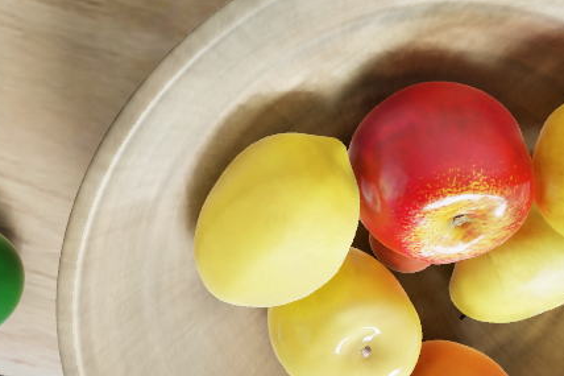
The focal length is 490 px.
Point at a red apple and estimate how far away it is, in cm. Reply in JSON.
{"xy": [426, 174], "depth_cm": 19.5}
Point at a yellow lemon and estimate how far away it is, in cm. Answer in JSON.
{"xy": [269, 223], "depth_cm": 19.1}
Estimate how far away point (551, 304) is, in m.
0.237
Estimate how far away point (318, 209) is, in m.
0.194
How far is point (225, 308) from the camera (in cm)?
26.8
